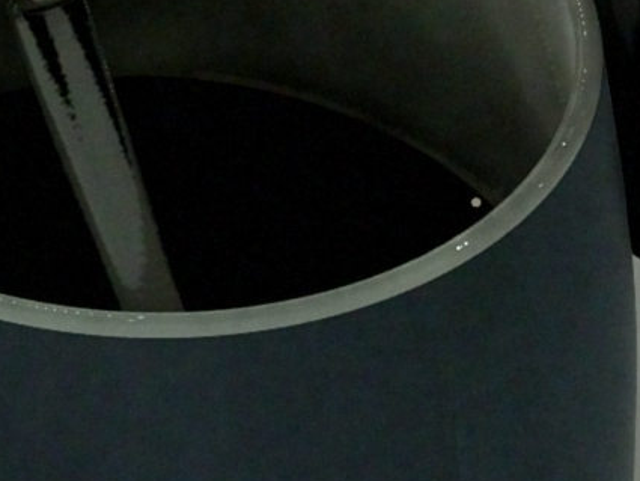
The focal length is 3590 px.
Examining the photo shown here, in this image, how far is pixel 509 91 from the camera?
346mm

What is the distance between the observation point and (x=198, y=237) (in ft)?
1.16

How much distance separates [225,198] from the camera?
0.36m

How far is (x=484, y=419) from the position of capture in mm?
301

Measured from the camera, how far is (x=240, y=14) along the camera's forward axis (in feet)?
1.19

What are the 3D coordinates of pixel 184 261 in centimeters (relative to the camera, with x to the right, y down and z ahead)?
(-1.3, 0.2, 35.1)

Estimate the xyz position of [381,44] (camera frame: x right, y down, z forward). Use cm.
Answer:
(0.6, -1.9, 35.8)

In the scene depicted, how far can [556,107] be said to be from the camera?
33.7 cm

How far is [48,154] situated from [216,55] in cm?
2.0

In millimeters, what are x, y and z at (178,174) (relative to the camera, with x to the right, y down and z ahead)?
(-14, -7, 361)

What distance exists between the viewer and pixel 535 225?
0.30 meters

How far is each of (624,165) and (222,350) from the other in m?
0.06

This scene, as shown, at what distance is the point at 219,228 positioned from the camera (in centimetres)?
35.5

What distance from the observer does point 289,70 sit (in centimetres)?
36.7
